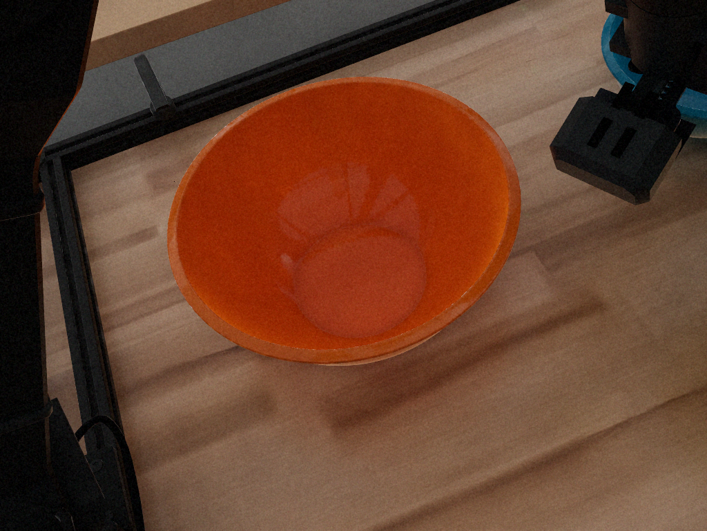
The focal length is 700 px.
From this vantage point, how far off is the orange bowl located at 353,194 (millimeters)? 534
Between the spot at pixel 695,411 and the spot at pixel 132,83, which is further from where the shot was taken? spot at pixel 132,83
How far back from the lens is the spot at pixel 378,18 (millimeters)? 2049
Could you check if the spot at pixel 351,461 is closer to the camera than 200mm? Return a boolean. False
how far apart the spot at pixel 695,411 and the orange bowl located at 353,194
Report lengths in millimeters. 275
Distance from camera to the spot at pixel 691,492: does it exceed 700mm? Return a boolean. False
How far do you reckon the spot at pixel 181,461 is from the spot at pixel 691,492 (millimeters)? 312
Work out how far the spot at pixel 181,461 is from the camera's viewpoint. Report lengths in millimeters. 457
